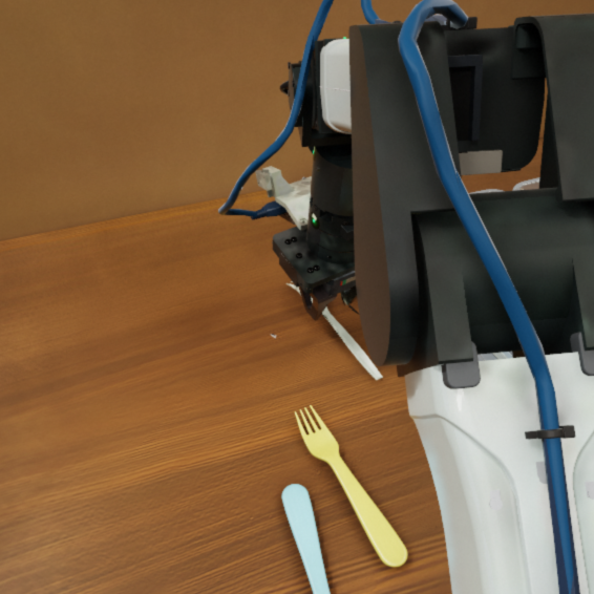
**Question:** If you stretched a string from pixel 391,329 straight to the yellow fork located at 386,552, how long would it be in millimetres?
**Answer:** 316 mm

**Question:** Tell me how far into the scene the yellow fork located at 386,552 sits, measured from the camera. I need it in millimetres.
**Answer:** 481 mm

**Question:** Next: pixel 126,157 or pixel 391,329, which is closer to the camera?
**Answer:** Pixel 391,329

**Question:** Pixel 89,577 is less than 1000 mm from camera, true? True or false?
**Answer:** True

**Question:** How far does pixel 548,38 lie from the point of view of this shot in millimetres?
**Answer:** 232 mm

